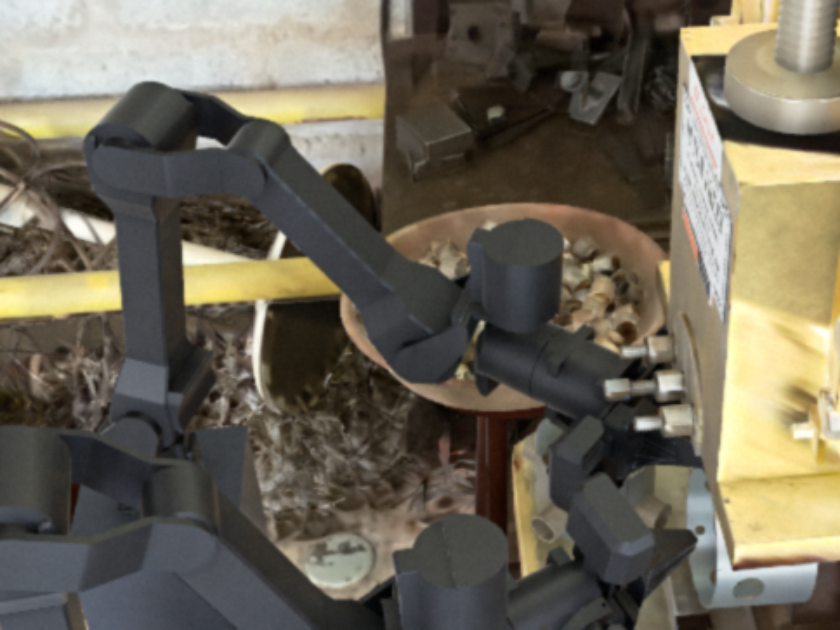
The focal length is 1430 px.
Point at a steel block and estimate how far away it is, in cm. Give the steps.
Pixel: (436, 134)
Edge pixels: (403, 151), (468, 126)
Size in the image = √((468 − 403)² + (151 − 126)²) = 70 px
Actual size ≈ 10.3 cm
Distance from the camera = focal length × actual size ÷ size in the image = 1430 × 10.3 ÷ 70 = 210.4 cm
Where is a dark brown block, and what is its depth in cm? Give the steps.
Pixel: (599, 26)
Edge pixels: (567, 7), (622, 19)
Size in the image = √((622 − 567)² + (19 − 7)²) = 56 px
Actual size ≈ 8.9 cm
Distance from the camera = focal length × actual size ÷ size in the image = 1430 × 8.9 ÷ 56 = 227.3 cm
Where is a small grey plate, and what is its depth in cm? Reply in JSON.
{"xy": [571, 99], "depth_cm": 205.5}
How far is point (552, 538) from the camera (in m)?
1.177
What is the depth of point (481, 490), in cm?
194.5
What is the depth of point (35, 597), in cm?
72.8
